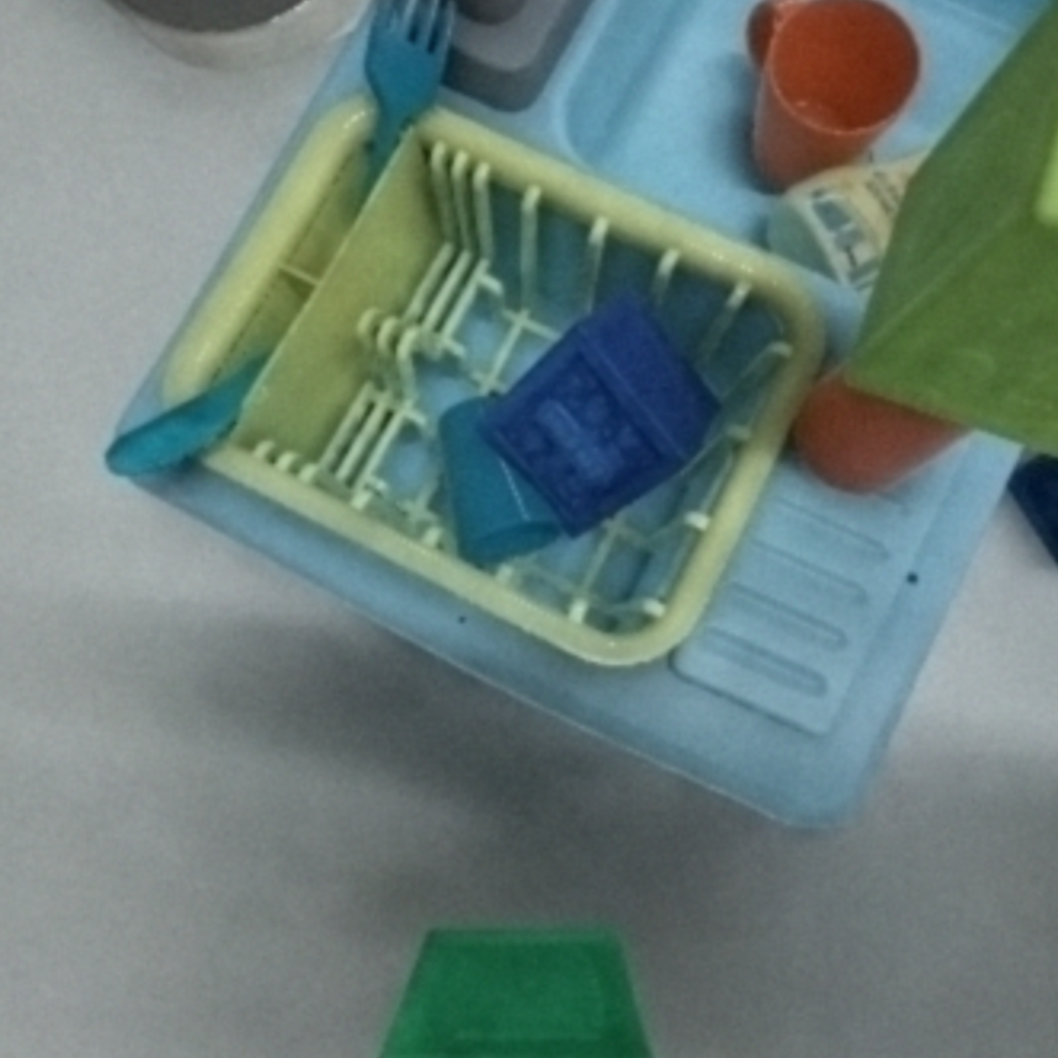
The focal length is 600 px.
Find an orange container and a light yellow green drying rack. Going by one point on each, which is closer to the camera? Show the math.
Orange container: at (816, 68), depth: about 25.3 cm
Light yellow green drying rack: at (401, 250), depth: about 21.7 cm
Depths: 21.7 < 25.3
Answer: light yellow green drying rack
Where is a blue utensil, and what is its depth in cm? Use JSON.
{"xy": [158, 452], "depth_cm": 16.5}
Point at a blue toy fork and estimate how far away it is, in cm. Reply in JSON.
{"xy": [404, 91], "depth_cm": 19.0}
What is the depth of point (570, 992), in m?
0.136
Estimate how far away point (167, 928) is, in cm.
26.9
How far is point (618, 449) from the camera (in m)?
0.188
